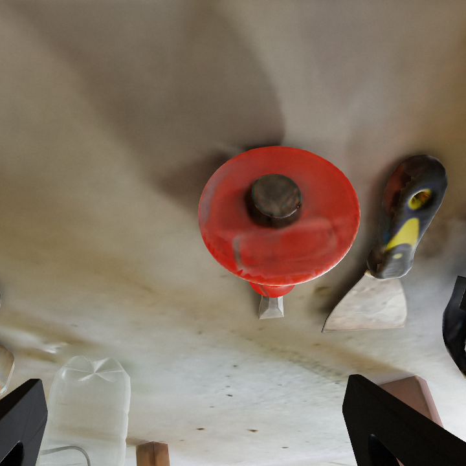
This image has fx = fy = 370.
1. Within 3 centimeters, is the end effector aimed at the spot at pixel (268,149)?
no
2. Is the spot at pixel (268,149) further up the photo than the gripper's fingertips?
yes
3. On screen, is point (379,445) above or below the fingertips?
below
